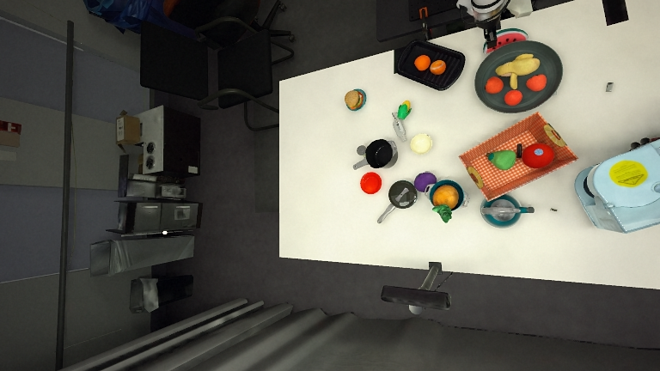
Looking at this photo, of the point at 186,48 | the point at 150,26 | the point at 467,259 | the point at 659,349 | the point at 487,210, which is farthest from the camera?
the point at 186,48

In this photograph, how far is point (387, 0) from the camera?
3.955 feet

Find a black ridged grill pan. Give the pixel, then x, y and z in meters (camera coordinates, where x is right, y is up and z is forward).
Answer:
(411, 71), at (0.335, 0.469, 1.154)

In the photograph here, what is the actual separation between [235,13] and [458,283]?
2334 mm

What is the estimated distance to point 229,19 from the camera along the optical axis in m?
1.866

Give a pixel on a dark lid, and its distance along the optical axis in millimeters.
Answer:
[397, 196], 1108 millimeters

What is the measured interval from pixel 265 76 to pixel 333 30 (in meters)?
0.772

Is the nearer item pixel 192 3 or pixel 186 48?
pixel 192 3

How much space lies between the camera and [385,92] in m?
1.202

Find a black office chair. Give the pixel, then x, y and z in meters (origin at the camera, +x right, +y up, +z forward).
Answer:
(179,68), at (-1.012, 0.787, 1.879)

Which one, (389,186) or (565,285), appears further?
(565,285)

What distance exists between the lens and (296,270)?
2.243 metres

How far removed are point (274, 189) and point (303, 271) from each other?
728 millimetres

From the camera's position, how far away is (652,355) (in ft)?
4.039

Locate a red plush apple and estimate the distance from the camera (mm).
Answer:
[544,155], 862 mm

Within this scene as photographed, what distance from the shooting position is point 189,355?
1.424m

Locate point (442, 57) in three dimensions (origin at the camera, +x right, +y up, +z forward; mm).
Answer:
(441, 502, 1102)

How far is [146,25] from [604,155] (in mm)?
2384

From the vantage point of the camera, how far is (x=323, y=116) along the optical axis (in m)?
1.336

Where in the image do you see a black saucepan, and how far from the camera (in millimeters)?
[383,157], 1177 millimeters

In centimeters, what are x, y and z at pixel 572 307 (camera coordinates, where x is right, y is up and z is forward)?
(125.6, -62.9, 145.0)

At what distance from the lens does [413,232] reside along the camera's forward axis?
1.105 m

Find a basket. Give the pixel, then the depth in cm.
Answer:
(526, 135), 94.7 cm
